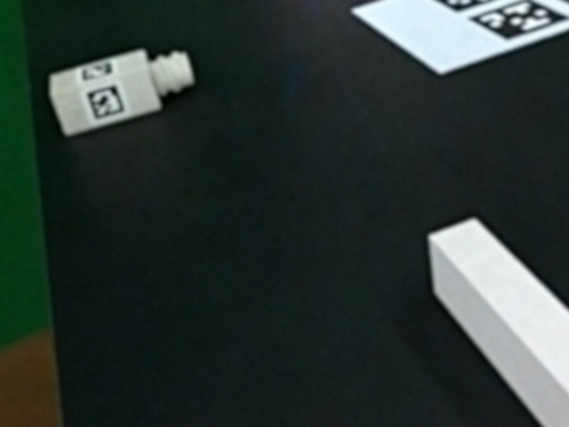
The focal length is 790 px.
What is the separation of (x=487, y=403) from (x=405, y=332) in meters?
0.04

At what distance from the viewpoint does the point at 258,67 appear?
20.85 inches

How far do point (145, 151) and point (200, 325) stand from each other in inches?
6.36

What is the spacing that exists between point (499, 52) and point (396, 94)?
0.07 m

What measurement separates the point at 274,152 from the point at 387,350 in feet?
0.54

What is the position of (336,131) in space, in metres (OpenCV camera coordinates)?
(0.029, -0.046, 0.442)

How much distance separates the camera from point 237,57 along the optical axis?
54.9 cm

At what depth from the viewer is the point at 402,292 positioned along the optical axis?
329 millimetres

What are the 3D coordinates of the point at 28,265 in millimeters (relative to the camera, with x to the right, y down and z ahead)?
(-458, 93, 1405)

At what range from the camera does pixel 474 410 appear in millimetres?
276

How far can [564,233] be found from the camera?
34.0 cm

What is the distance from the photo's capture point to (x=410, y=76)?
48.0 cm

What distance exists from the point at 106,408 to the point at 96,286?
0.251 ft

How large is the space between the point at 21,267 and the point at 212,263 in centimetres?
112.3

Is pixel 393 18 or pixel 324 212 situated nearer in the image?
pixel 324 212

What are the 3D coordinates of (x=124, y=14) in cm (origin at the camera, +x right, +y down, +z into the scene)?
(-13.7, -17.1, 66.6)

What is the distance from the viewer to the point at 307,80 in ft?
1.64

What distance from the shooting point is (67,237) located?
40.6 centimetres

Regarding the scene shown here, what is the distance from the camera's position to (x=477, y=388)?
0.928ft
